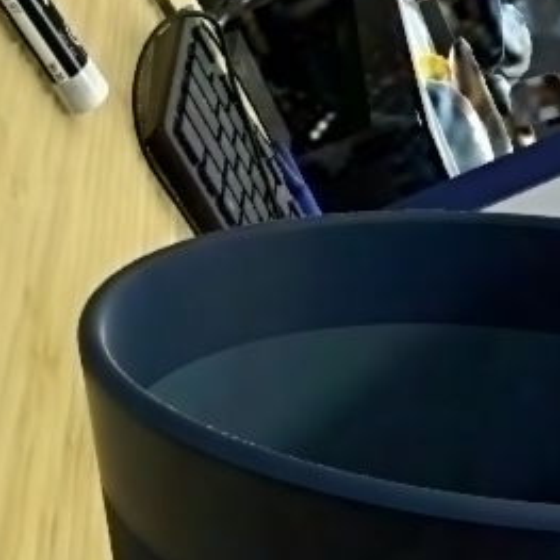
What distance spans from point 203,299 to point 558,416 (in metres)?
0.052

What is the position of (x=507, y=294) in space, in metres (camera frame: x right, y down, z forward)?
(0.030, 0.002, 0.164)

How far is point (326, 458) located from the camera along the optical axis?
0.546 feet

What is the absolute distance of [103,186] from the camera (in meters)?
0.492

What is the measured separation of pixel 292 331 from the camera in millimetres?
161

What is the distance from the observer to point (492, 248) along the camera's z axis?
0.163 m

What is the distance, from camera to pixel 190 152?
569 millimetres

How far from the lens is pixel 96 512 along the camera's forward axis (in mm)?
364

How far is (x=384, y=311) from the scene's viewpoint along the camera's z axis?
0.541 ft

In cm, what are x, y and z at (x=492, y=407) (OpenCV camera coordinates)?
(2.9, 1.8, 16.8)

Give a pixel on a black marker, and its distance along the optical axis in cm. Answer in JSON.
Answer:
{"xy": [67, 77], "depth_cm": 47.2}

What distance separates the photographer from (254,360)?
0.518ft

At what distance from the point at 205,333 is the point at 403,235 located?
31mm
